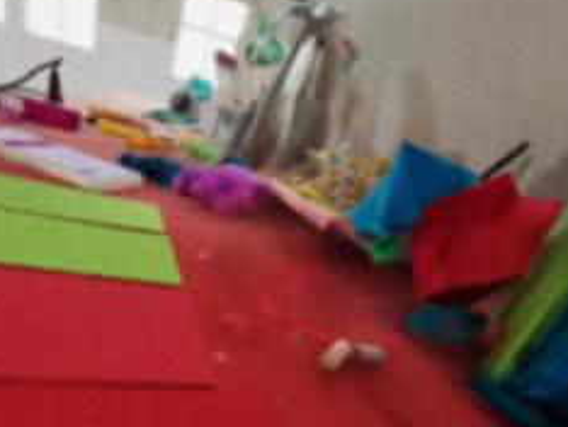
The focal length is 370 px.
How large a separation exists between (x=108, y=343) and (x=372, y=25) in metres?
0.773

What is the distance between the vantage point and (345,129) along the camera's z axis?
83.8cm

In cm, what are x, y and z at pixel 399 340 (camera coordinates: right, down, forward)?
(6.4, 7.8, 21.7)

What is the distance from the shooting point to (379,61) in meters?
0.746

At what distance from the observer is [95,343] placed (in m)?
0.120

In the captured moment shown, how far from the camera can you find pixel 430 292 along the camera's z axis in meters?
0.239

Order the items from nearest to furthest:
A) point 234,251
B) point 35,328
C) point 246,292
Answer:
point 35,328
point 246,292
point 234,251

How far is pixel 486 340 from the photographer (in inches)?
10.39

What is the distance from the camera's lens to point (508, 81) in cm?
48.4

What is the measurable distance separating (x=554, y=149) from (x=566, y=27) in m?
0.104

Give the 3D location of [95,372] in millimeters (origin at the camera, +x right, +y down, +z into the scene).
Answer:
(-64, 54, 106)

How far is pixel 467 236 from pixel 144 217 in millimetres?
219

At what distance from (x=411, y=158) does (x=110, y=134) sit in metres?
0.472

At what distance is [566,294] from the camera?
0.175 m

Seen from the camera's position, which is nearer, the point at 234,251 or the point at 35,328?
the point at 35,328

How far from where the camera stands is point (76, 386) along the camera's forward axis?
0.099 meters

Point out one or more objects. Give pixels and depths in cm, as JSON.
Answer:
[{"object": "red sheet", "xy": [127, 333], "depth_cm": 13.3}, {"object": "red origami", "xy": [447, 236], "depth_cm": 26.3}]

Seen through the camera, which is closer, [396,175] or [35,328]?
[35,328]
